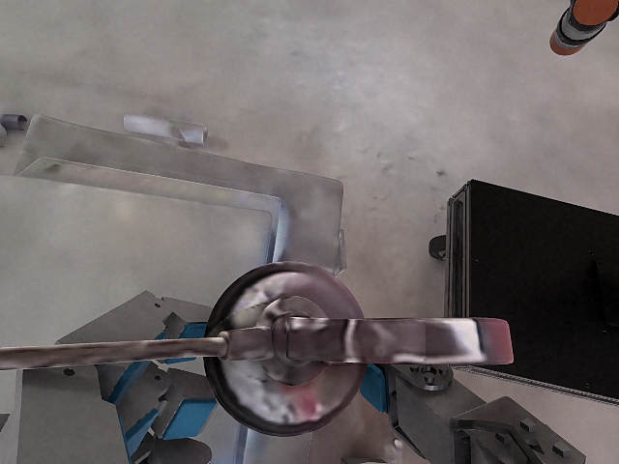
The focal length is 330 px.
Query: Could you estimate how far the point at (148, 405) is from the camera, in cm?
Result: 13.8 cm
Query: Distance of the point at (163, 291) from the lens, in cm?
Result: 25.3 cm
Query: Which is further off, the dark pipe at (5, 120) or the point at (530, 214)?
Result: the dark pipe at (5, 120)
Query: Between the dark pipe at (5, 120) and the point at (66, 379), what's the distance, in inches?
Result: 60.7 in
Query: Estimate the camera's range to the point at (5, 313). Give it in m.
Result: 0.229 m
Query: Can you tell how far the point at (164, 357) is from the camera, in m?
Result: 0.101 m
